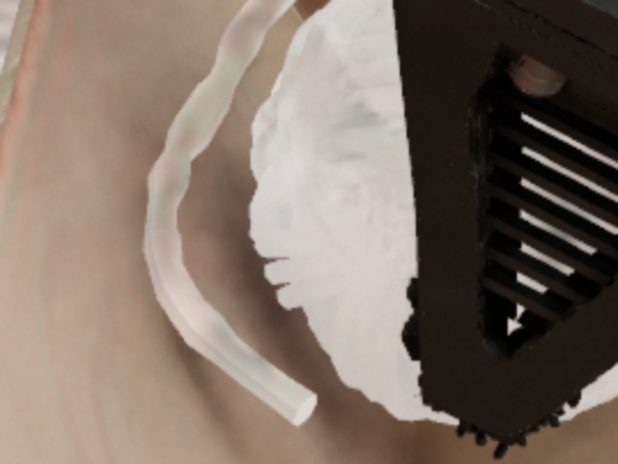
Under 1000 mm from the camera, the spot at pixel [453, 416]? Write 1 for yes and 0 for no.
1
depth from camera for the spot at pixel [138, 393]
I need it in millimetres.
Approximately 766 mm
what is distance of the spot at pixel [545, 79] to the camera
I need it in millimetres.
Approximately 749 mm
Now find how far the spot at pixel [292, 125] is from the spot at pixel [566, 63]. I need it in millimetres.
Approximately 85 mm
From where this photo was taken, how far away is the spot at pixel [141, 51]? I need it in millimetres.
Approximately 833 mm
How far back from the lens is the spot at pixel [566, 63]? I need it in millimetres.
Approximately 744 mm
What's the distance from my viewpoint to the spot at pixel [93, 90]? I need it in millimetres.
Approximately 805 mm
